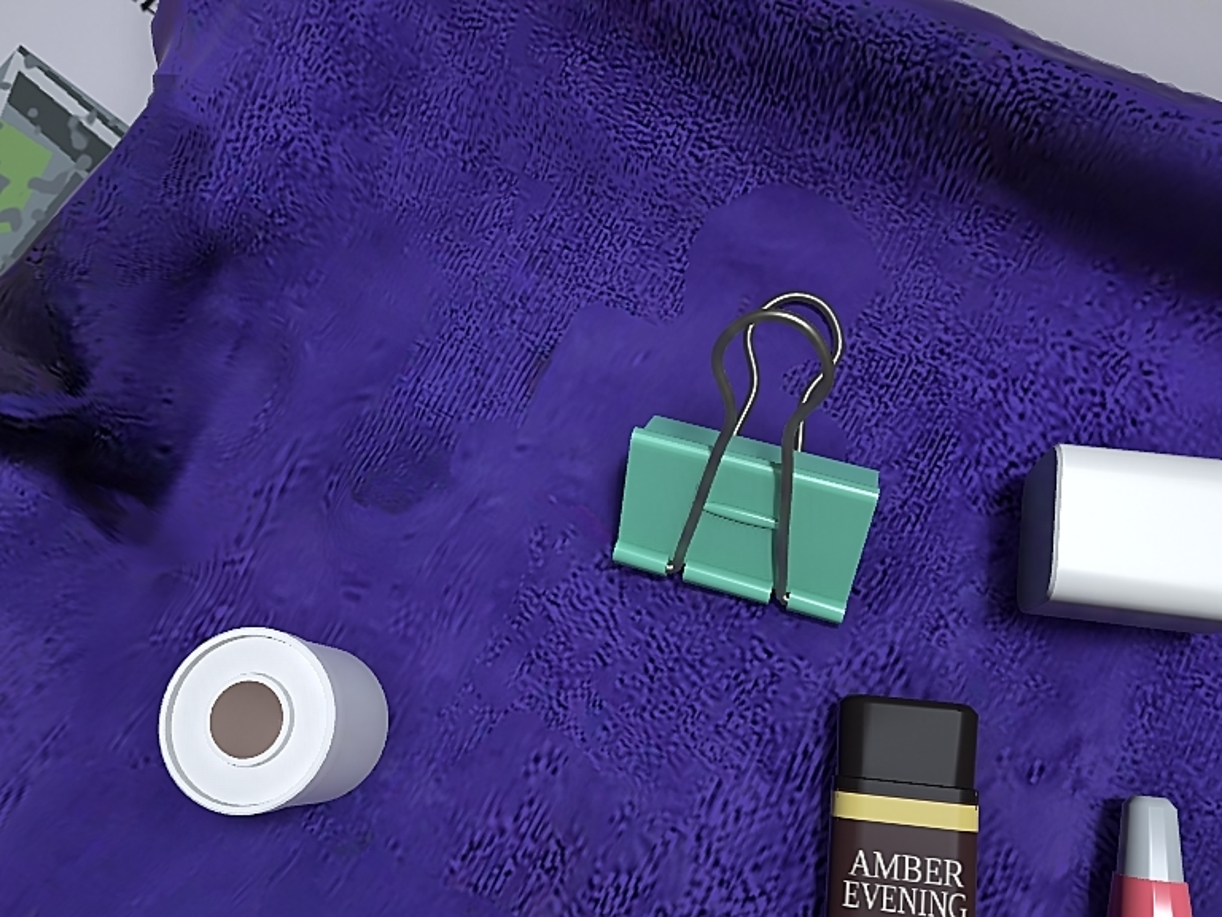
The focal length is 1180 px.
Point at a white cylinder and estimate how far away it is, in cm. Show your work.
Position in the image: (241, 723)
Edges: (159, 721), (387, 721)
Span in pixels = 387 - 159 = 228 px
Actual span: about 3.8 cm
Distance from the camera = focal length * actual span / span in pixels = 1180 * 3.8 / 228 = 19.7 cm
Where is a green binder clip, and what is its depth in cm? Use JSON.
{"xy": [735, 513], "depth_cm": 19.4}
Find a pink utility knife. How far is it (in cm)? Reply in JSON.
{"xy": [1136, 890], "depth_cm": 17.6}
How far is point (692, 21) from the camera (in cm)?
20.9
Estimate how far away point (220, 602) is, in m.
0.219
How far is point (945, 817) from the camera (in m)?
0.184
